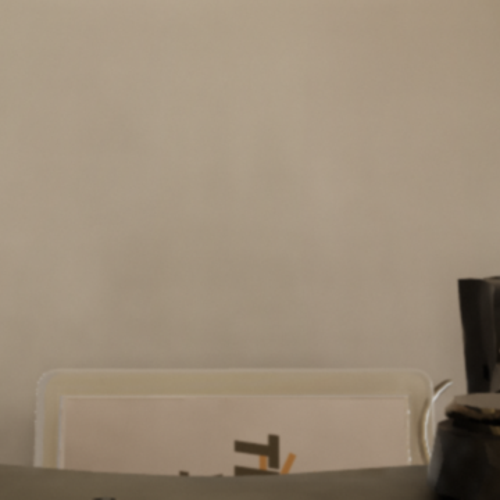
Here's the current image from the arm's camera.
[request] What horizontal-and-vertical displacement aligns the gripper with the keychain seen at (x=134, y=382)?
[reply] left: 13 mm / up: 12 mm
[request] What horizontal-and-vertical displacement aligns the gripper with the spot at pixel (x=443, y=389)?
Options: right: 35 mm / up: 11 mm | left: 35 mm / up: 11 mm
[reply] right: 35 mm / up: 11 mm
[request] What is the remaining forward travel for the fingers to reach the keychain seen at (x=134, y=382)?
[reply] 7 mm
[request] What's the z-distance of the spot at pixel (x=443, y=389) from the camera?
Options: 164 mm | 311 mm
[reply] 164 mm
